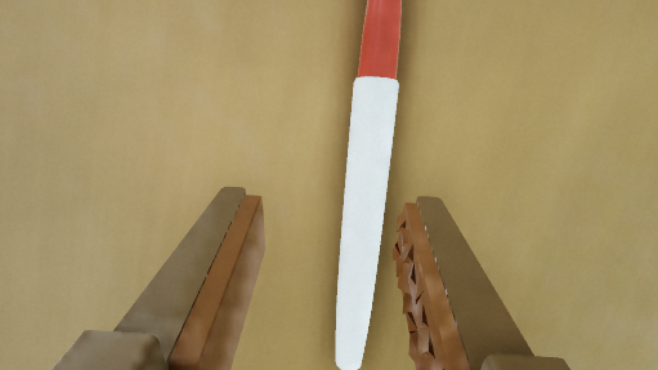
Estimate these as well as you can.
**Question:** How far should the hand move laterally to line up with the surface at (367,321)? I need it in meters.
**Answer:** Right by 0.011 m.

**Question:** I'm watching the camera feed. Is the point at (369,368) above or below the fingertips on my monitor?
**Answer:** Below.

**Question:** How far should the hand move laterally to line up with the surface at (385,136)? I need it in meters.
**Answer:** Right by 0.014 m.

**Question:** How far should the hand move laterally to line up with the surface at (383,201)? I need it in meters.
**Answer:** Right by 0.014 m.

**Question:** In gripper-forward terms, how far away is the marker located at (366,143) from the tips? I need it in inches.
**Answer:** Around 1.5 in.

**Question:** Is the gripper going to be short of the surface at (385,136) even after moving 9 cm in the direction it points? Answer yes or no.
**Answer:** No.

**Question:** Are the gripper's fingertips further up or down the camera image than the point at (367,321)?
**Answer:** Up.

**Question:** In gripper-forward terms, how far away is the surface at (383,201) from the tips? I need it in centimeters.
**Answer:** Around 3.4 cm.

